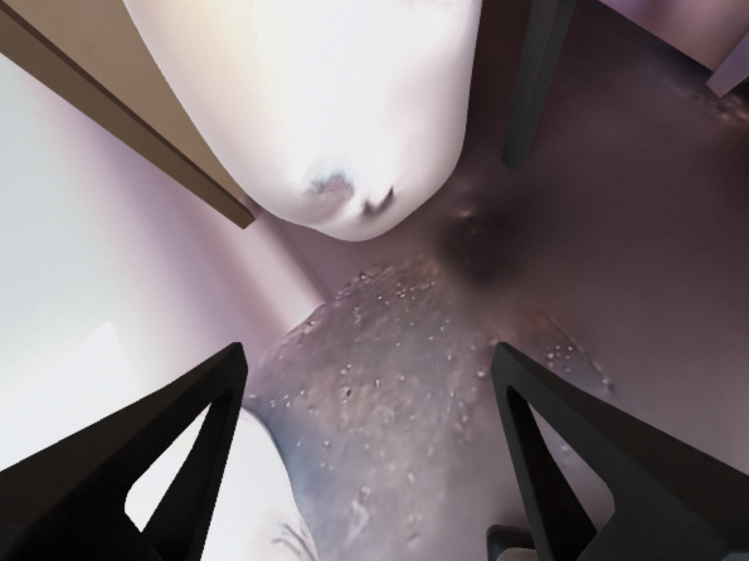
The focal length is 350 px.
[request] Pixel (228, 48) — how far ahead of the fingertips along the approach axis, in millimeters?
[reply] 333 mm
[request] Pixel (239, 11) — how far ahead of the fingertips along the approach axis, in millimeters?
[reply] 327 mm
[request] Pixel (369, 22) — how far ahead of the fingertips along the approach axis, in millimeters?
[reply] 410 mm
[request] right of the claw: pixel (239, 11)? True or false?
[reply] false
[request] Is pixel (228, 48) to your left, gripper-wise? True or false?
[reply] true
